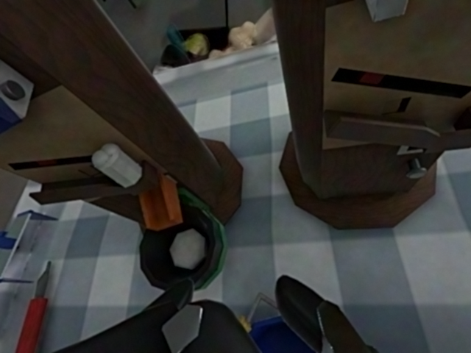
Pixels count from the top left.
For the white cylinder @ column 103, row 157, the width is 1.6 cm.
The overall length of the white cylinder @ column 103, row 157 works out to 2.9 cm.
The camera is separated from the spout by 18.7 cm.
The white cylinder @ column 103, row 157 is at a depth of 13.6 cm.
